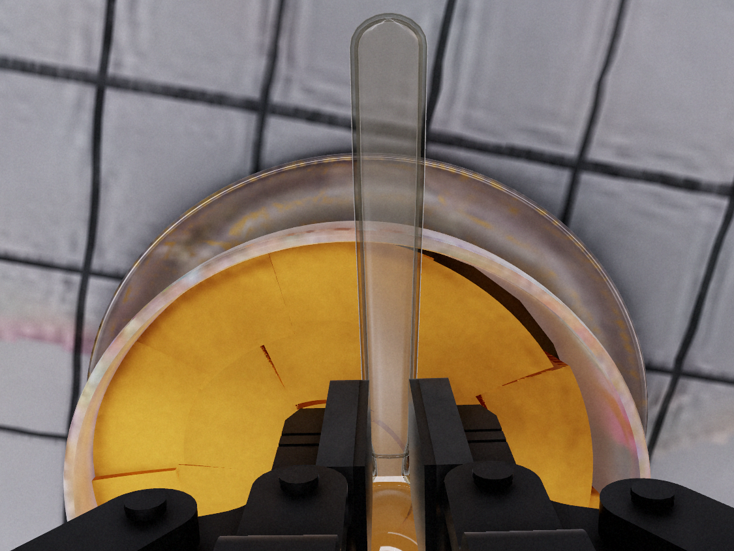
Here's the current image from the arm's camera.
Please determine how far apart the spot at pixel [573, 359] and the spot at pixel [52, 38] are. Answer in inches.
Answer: 5.4
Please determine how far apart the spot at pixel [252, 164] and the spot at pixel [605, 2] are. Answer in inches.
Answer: 3.5
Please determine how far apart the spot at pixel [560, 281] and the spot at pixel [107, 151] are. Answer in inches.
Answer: 4.5
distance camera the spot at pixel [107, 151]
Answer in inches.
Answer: 8.5
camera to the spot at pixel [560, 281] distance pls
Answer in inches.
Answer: 8.7
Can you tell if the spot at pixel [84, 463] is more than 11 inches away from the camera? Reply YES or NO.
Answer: NO.
